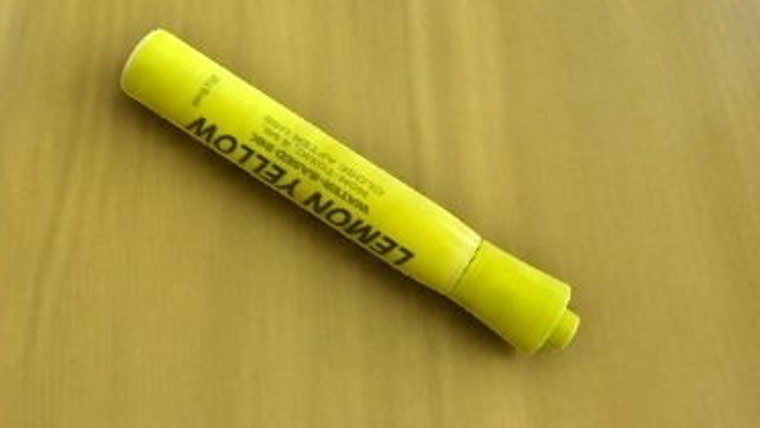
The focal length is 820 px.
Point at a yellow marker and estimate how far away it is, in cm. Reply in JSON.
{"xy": [276, 147], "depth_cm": 19.0}
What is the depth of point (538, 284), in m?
0.183
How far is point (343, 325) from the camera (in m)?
0.192
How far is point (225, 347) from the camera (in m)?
0.186
